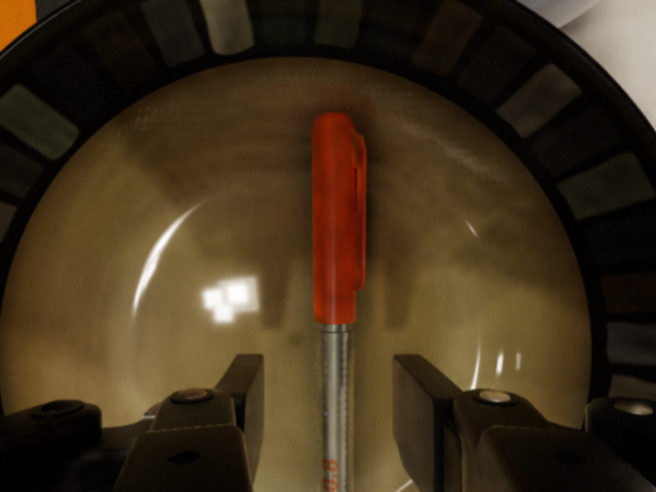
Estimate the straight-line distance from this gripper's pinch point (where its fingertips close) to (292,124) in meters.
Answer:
0.082

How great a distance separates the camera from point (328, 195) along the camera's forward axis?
13.0 centimetres

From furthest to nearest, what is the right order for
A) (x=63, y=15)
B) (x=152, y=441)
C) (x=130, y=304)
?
1. (x=130, y=304)
2. (x=63, y=15)
3. (x=152, y=441)

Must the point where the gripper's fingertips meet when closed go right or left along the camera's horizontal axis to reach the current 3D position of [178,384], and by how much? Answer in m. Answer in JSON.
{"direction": "left", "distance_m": 0.049}

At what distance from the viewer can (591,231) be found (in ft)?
0.412

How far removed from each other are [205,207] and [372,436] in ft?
0.306

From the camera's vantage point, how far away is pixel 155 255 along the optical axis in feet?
0.472

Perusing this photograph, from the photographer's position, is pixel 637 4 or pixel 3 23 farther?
pixel 3 23

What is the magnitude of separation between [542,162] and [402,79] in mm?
45

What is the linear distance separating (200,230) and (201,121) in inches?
1.36

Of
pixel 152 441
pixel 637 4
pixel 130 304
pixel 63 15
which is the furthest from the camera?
pixel 637 4

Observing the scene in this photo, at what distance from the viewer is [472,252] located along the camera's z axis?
0.486 feet

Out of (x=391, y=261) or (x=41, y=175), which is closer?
(x=41, y=175)

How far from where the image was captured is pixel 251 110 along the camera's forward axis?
0.137 metres

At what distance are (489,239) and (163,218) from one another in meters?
0.105

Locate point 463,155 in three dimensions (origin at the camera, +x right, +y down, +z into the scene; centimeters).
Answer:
(4.1, -2.7, 13.8)

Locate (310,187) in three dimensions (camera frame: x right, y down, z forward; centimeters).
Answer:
(-0.6, -1.9, 14.8)

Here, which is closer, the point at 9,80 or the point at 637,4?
the point at 9,80

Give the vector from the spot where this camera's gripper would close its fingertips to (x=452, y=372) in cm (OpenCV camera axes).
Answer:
(4.1, 0.3, 3.3)

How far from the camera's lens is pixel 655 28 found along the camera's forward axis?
173mm

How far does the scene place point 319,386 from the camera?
0.133 metres

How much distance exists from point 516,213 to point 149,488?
128 mm

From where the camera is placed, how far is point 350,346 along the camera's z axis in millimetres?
133

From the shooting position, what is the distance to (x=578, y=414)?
13.1 centimetres

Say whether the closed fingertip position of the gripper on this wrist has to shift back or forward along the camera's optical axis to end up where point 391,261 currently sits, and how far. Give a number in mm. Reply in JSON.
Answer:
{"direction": "forward", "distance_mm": 32}

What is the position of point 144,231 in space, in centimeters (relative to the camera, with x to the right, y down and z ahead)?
(-6.0, -0.5, 14.2)

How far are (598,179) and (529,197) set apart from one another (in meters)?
0.018
